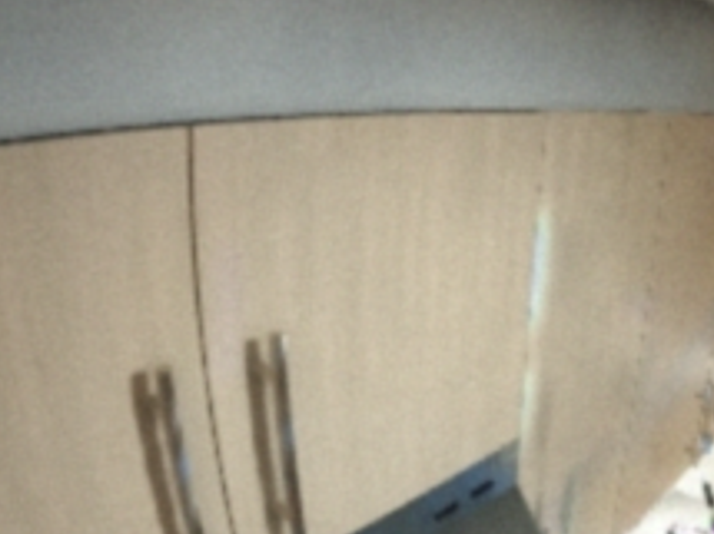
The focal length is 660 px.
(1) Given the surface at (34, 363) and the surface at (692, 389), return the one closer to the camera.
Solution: The surface at (34, 363).
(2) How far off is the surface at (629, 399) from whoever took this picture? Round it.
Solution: Roughly 0.95 m.
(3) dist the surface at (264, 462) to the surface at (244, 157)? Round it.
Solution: Roughly 0.24 m.
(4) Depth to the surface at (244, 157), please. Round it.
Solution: Roughly 0.45 m.
